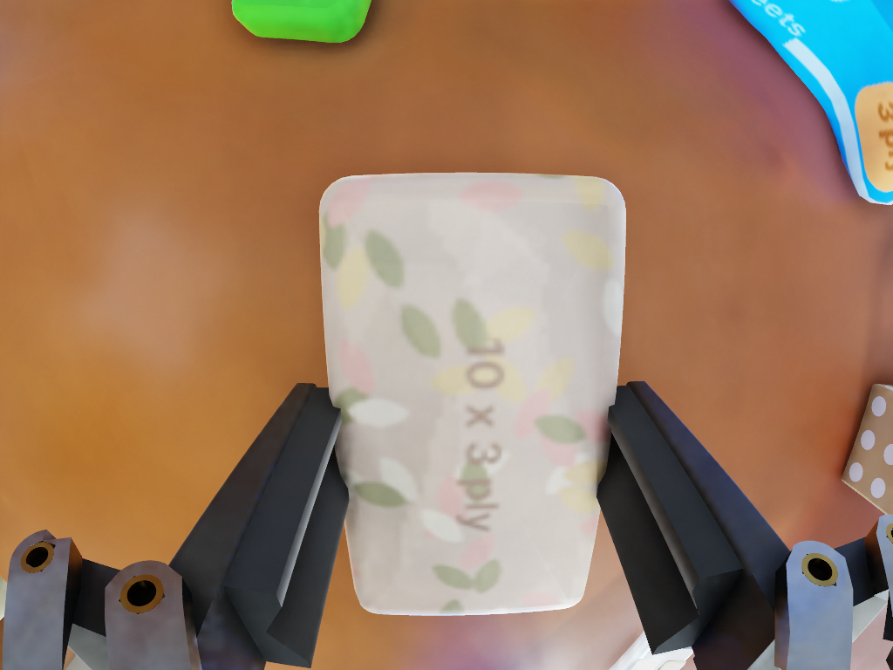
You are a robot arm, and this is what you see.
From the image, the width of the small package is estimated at 58 mm.
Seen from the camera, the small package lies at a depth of 89 mm.
